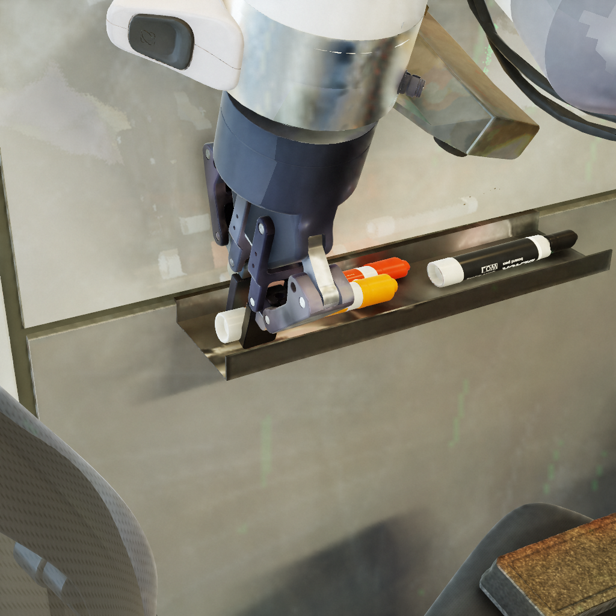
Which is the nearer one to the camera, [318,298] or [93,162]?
[318,298]

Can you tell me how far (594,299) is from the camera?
2.610 ft

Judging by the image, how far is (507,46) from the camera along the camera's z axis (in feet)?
1.40

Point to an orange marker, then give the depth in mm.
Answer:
(224,325), 554 mm

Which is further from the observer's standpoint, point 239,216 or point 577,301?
point 577,301

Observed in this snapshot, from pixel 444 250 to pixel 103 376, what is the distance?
25.9 centimetres

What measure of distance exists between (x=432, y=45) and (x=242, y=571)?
443 millimetres

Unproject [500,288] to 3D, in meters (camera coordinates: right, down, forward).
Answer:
(0.127, -0.013, 0.610)

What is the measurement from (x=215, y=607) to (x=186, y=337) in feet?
0.83

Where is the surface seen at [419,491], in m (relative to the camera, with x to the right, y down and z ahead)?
(0.095, 0.157, 0.794)

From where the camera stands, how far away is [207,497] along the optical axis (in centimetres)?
66.8

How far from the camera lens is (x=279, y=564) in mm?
743

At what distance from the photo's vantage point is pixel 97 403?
0.58 meters

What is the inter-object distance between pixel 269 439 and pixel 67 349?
0.593 ft

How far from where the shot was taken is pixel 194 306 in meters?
0.58

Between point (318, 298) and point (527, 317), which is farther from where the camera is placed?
point (527, 317)

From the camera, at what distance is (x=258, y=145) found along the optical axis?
417mm

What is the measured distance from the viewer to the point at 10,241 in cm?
50.9

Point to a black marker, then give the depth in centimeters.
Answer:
(495,257), 64.0 centimeters
